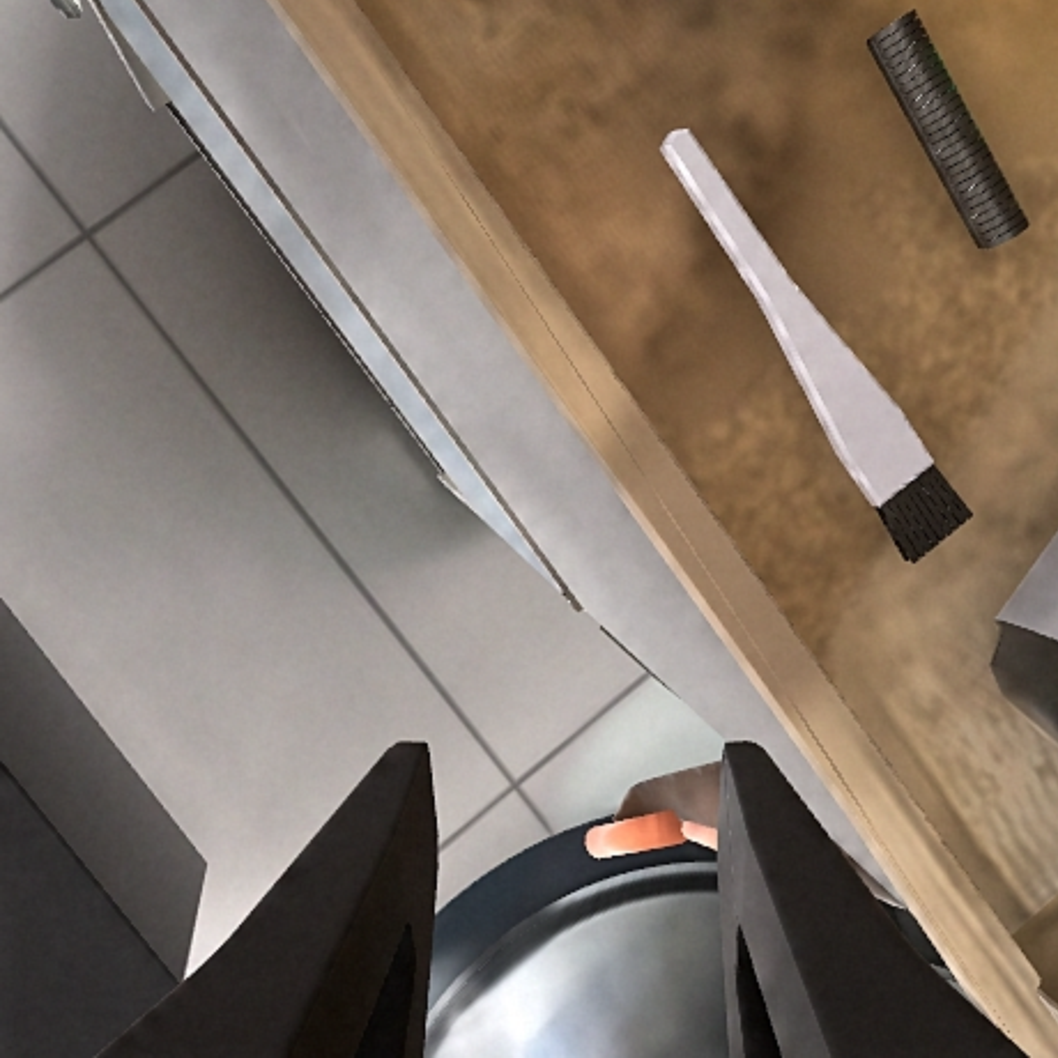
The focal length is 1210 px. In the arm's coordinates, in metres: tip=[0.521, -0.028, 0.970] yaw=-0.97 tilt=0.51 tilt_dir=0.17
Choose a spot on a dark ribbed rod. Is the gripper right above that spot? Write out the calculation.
Dark ribbed rod: at (925, 90)
Spot straight below the gripper: (338, 415)
Gap right in the picture: about 0.066 m
Gap up in the picture: about 0.078 m
Picture right, in the arm's axes = (cos(yaw), sin(yaw)) = (cos(-0.97), sin(-0.97)) = (0.565, -0.825)
Picture up, in the arm's axes = (-sin(yaw), cos(yaw)) = (0.825, 0.565)
Move = gap right * picture right + gap up * picture up = 0.066 * (0.565, -0.825) + 0.078 * (0.825, 0.565) = (0.102, -0.010) m
Target = tip + move = (0.521, -0.028) + (0.102, -0.010) = (0.623, -0.038) m
Length of the move = sqrt(0.102^2 + (-0.010)^2) = 0.102 m
Lined up (within 0.02 m)? 0.102 >= 0.02, so no
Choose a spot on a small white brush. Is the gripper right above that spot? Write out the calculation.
Small white brush: at (884, 472)
Spot straight below the gripper: (338, 415)
Gap right in the picture: about 0.060 m
Gap up in the picture: about 0.023 m (measured in the arm's xy plane; from this camera angle, the point appears below the landing spot)
Picture right, in the arm's axes = (cos(yaw), sin(yaw)) = (cos(-0.97), sin(-0.97)) = (0.565, -0.825)
Picture up, in the arm's axes = (-sin(yaw), cos(yaw)) = (0.825, 0.565)
Move = gap right * picture right + gap up * picture up = 0.060 * (0.565, -0.825) + 0.023 * (0.825, 0.565) = (0.053, -0.037) m
Target = tip + move = (0.521, -0.028) + (0.053, -0.037) = (0.574, -0.065) m
Length of the move = sqrt(0.053^2 + (-0.037)^2) = 0.065 m
Lined up (within 0.02 m)? 0.065 >= 0.02, so no
